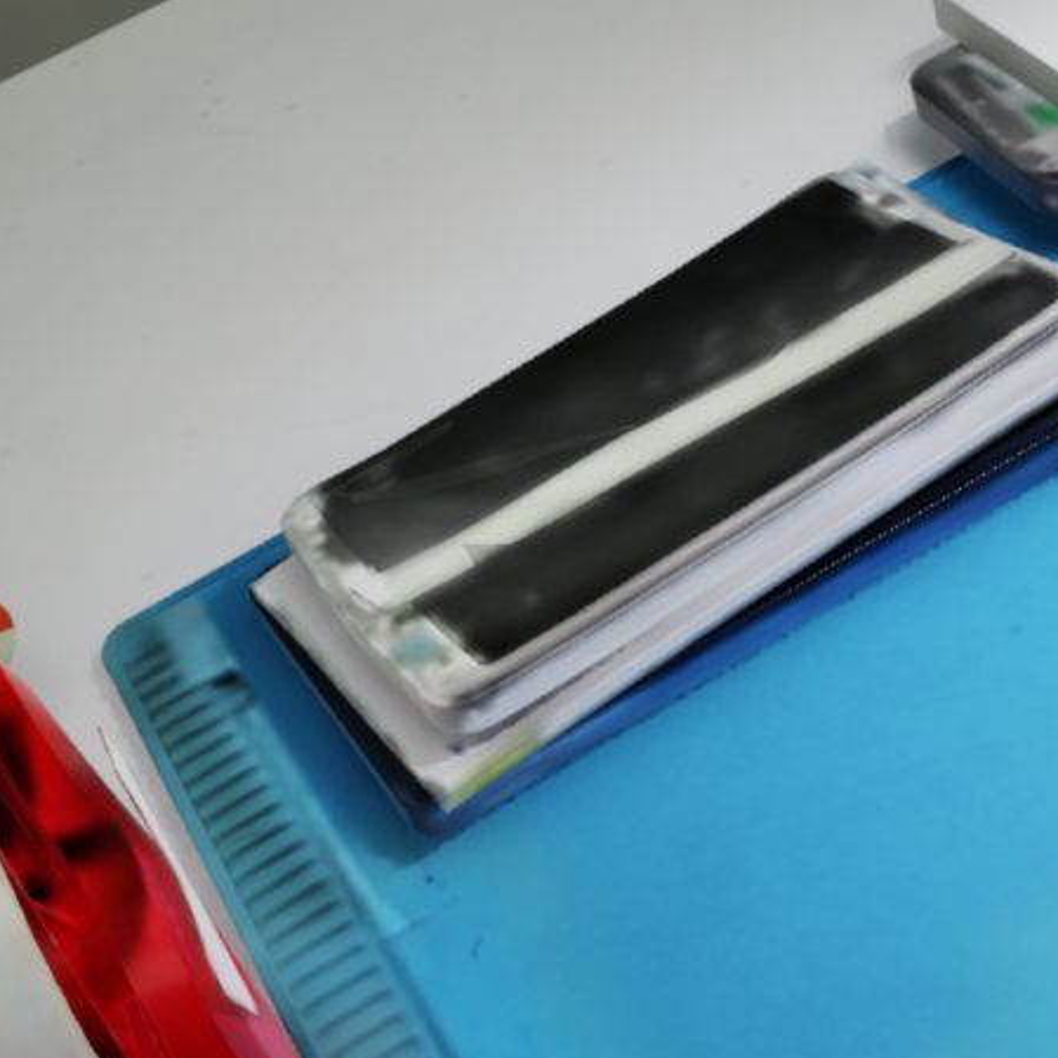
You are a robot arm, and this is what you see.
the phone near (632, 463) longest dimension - 157 millimeters
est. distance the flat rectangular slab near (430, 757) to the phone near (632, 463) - 75 millimeters
